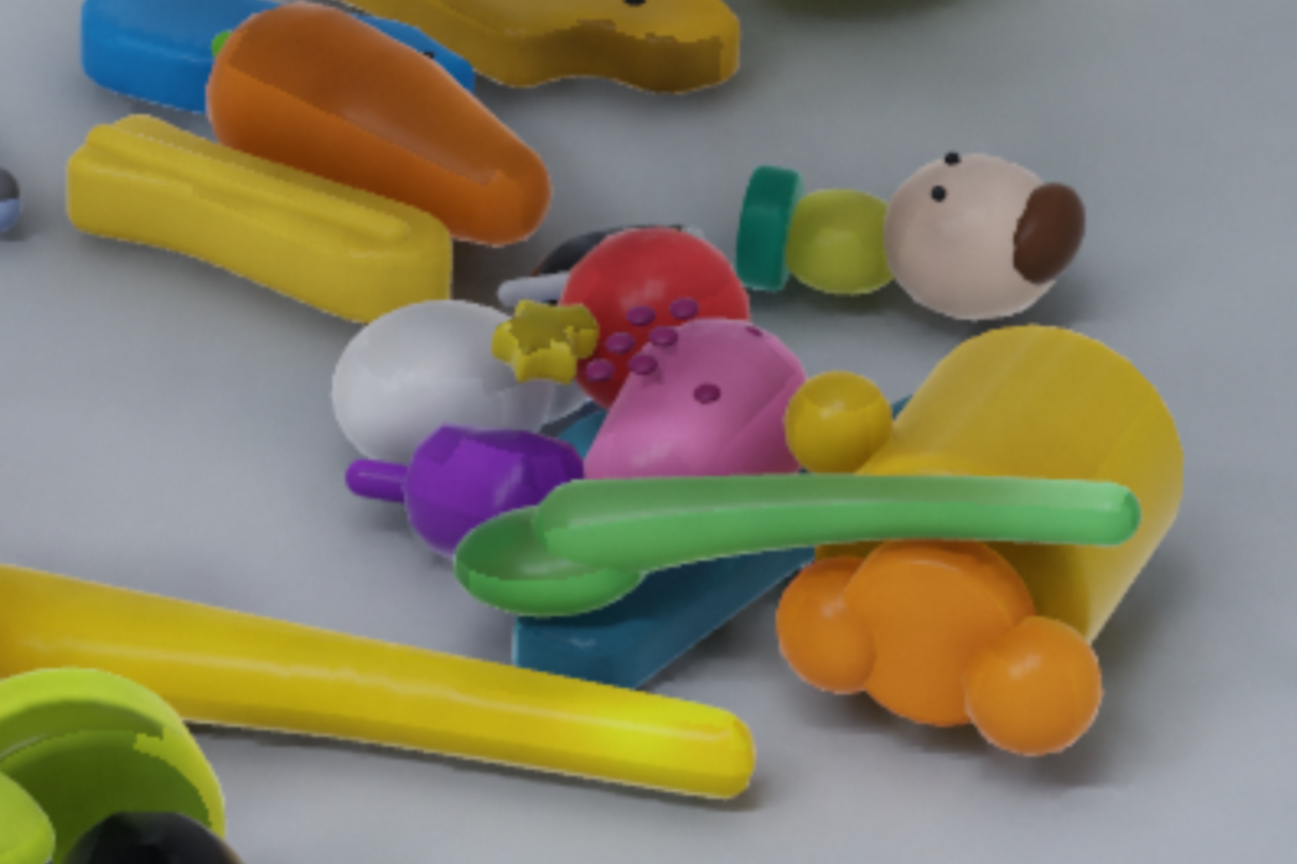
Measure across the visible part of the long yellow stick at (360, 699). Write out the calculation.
Actual size ≈ 1.5 cm
Edges: (353, 739), (372, 639)
Apparent size = sqrt((372 - 353)^2 + (739 - 639)^2) = 102 px
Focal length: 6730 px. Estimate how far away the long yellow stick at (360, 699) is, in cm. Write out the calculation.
Distance = focal length * actual size / apparent size = 6730 * 1.5 / 102 = 99.0 cm
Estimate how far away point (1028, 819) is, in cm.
94.9
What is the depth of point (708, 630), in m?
0.988
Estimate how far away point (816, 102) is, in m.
1.143
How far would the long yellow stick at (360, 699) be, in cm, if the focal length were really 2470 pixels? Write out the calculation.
Distance = focal length * actual size / apparent size = 2470 * 1.5 / 102 = 36.3 cm
